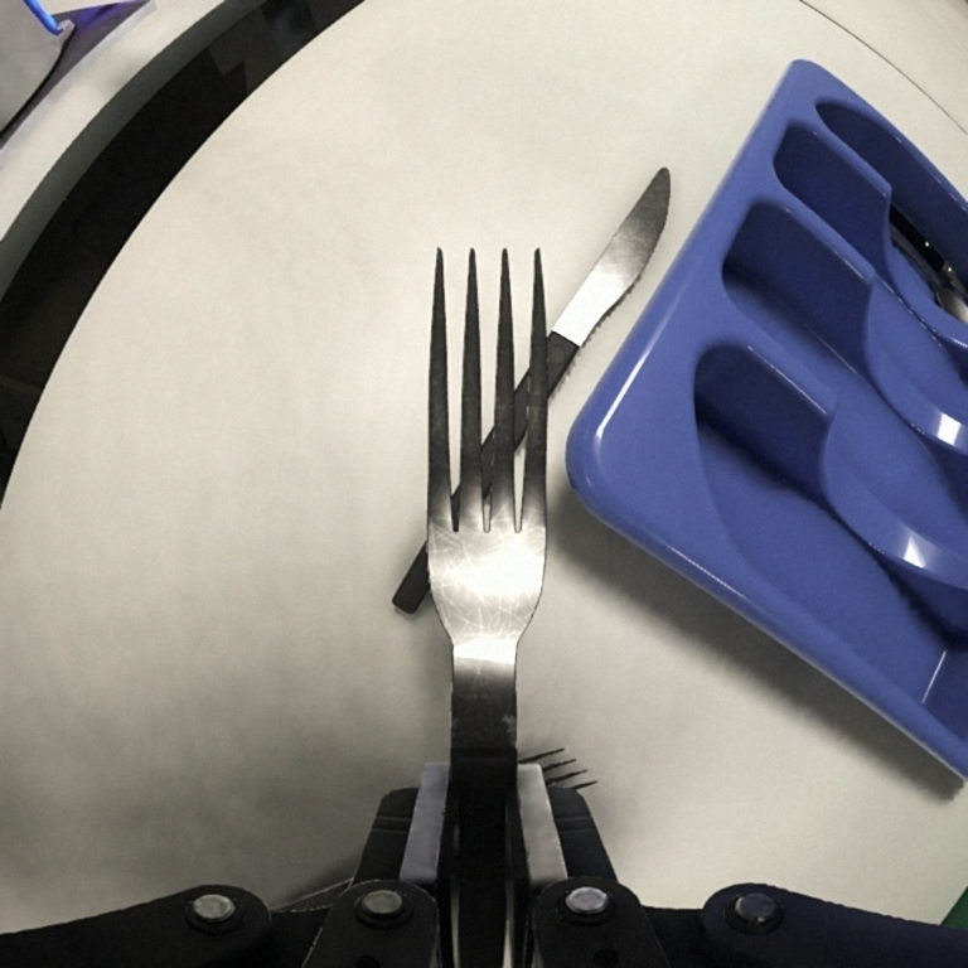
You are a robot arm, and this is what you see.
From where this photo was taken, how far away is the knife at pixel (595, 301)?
17.0 centimeters

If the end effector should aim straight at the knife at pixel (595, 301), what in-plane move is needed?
right: 4.2 centimeters, up: 13.9 centimeters

